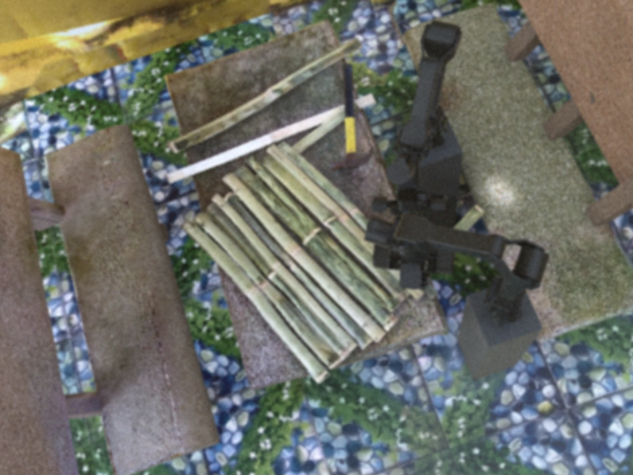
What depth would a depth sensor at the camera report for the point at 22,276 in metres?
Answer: 2.03 metres
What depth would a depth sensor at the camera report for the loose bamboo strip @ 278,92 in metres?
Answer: 2.02 metres
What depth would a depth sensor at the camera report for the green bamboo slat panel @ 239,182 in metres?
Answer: 1.92 metres
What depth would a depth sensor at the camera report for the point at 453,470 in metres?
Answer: 2.17 metres
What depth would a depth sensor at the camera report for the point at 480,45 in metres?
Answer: 2.23 metres
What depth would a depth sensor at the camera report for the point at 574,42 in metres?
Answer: 1.97 metres
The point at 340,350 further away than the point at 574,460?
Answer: nope
